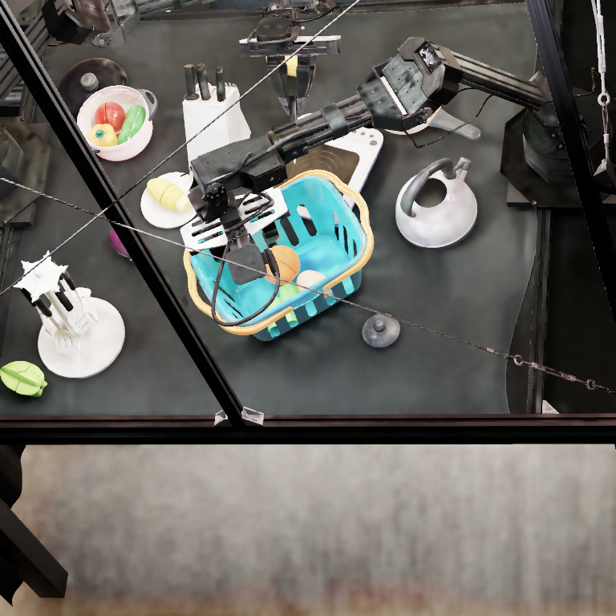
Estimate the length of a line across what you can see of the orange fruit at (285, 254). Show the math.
Physical span ≈ 4.8 cm
Edge pixels: (275, 246), (299, 267)
Span in pixels = √((299 − 275)² + (267 − 246)²) = 32 px
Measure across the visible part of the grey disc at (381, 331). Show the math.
Physical span ≈ 5.6 cm
Edge pixels: (363, 326), (397, 337)
Span in pixels = √((397 − 363)² + (337 − 326)²) = 36 px
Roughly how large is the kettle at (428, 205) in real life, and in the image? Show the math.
Physical span ≈ 12.1 cm
Edge pixels: (395, 210), (475, 199)
Span in pixels = √((475 − 395)² + (210 − 199)²) = 81 px
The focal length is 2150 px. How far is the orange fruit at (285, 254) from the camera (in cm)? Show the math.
Distance from the camera = focal length × physical span / span in pixels = 2150 × 4.8 / 32 = 322.5 cm
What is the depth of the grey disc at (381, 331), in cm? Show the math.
Distance from the camera = focal length × physical span / span in pixels = 2150 × 5.6 / 36 = 334.4 cm
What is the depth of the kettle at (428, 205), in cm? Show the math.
Distance from the camera = focal length × physical span / span in pixels = 2150 × 12.1 / 81 = 321.2 cm
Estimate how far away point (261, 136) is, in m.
2.868
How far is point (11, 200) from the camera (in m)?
3.402
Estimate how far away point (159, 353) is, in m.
3.246
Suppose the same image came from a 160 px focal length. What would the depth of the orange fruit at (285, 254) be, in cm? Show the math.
Distance from the camera = focal length × physical span / span in pixels = 160 × 4.8 / 32 = 24.0 cm
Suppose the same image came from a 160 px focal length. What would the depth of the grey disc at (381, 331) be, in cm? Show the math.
Distance from the camera = focal length × physical span / span in pixels = 160 × 5.6 / 36 = 24.9 cm
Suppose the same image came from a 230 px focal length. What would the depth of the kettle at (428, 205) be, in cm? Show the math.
Distance from the camera = focal length × physical span / span in pixels = 230 × 12.1 / 81 = 34.4 cm
